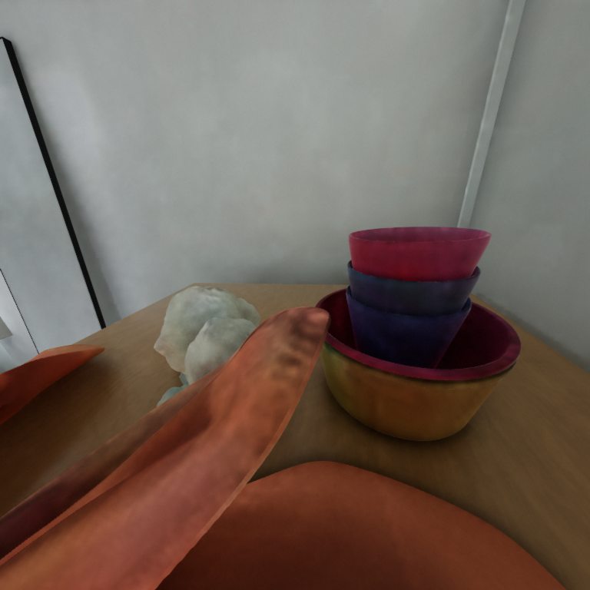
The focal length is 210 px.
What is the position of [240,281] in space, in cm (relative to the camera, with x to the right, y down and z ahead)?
(-13.2, -3.3, 51.0)

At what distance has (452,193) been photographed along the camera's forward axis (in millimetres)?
343

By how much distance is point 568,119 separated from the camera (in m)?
0.199

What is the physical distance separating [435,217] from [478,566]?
0.416 m

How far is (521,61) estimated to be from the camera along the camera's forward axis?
0.255 metres

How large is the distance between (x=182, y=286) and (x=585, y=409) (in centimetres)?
65.4

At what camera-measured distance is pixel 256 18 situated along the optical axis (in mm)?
318

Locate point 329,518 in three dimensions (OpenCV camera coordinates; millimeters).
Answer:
(11, 73, 68)

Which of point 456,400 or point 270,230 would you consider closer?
point 456,400

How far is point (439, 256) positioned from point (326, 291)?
24.4 cm

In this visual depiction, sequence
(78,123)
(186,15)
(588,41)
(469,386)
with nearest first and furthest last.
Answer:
(469,386), (588,41), (186,15), (78,123)

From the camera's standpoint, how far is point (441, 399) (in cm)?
9.6

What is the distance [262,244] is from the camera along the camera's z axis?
18.06 inches

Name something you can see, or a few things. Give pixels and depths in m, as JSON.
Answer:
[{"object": "blue cup", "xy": [449, 303], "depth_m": 0.109}, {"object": "bowl", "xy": [402, 411], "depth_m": 0.106}]

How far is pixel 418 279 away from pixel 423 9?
1.379ft

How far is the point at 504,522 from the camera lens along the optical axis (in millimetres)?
87

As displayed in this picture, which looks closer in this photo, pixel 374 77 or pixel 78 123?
pixel 374 77

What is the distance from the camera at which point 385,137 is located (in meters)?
0.337
